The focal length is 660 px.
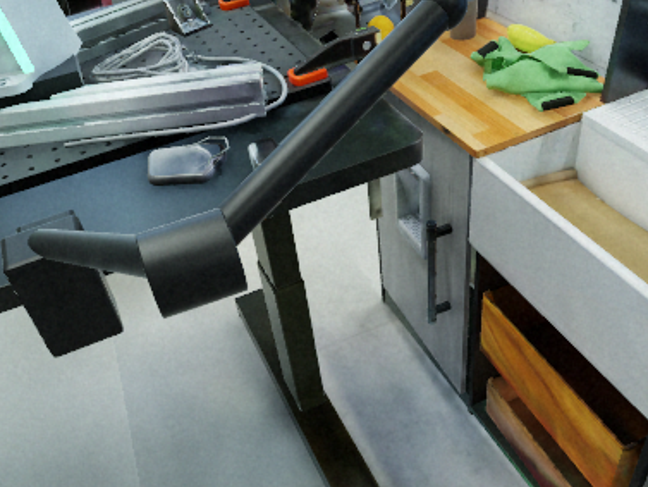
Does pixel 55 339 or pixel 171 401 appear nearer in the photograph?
pixel 55 339

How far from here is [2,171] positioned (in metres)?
0.641

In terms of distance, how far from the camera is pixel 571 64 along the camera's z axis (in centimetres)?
91.5

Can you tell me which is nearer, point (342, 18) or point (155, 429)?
point (155, 429)

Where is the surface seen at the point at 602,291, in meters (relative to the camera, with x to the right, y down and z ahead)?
(0.293, 0.051, 0.705)

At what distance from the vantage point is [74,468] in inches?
47.82

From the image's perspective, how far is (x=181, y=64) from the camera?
2.426ft

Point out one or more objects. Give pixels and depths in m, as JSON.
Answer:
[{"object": "green towel", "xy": [566, 81], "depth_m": 0.908}, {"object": "small case", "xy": [201, 162], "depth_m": 0.615}, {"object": "yellow banana", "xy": [519, 35], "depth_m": 1.021}]

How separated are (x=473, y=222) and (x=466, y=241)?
0.153 feet

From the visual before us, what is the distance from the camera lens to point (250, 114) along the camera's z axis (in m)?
0.661

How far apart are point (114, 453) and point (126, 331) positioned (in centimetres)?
32.3

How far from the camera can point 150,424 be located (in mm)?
1275

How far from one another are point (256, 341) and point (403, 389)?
30.8 centimetres

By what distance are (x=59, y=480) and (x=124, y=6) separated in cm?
85.3

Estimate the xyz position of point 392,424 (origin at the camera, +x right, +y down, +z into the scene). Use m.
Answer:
(0.127, 0.334, 1.215)

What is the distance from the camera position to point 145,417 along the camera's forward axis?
4.230 ft

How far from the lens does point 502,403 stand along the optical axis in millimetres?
1090

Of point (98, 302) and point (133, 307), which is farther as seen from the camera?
point (133, 307)
